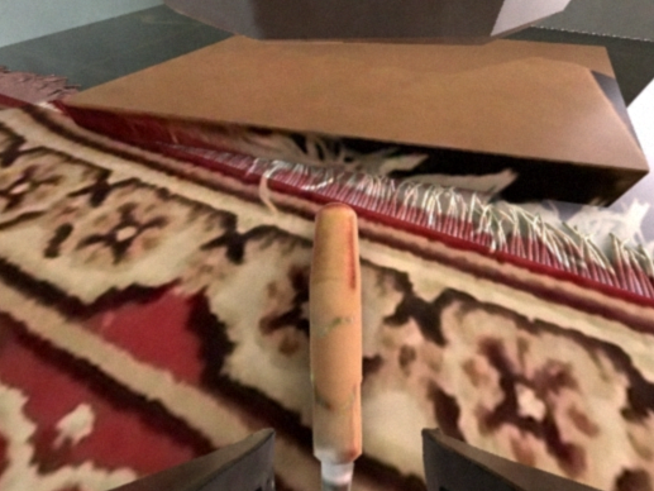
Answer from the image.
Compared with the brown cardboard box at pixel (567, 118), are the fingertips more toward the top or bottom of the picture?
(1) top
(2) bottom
(2)
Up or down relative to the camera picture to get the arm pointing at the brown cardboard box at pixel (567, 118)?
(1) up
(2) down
(1)
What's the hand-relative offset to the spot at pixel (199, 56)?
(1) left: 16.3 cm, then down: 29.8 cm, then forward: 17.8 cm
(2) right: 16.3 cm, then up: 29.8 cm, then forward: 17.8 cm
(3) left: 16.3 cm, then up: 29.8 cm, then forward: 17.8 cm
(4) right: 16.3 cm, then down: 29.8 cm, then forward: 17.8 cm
(3)
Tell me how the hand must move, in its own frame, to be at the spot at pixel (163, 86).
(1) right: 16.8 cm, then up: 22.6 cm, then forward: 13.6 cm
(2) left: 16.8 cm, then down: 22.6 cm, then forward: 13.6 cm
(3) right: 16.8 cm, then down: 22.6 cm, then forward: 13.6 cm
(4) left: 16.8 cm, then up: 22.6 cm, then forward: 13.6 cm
(4)
